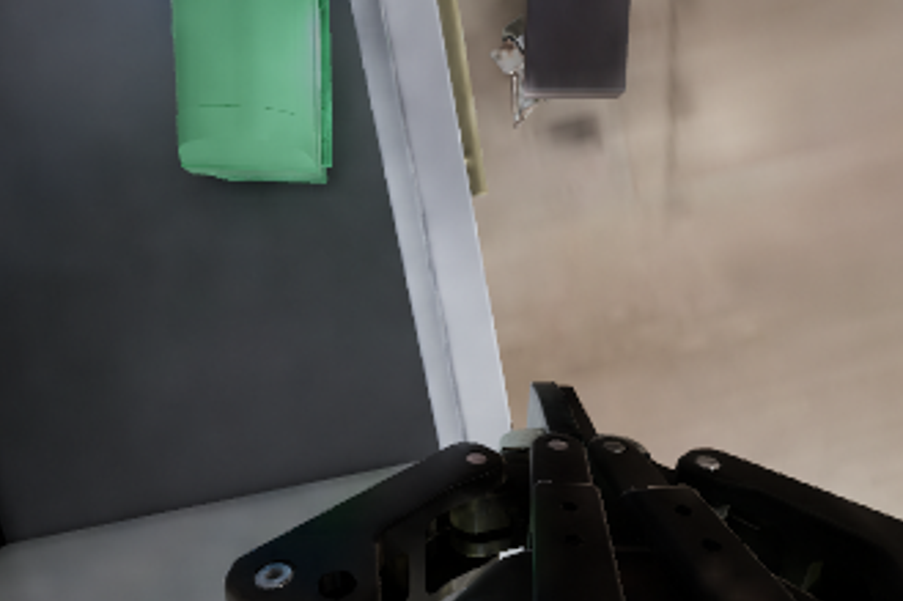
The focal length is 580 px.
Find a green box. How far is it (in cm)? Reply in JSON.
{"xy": [242, 127], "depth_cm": 30.8}
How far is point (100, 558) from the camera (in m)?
0.362
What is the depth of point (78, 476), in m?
0.426
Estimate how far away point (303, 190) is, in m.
0.407
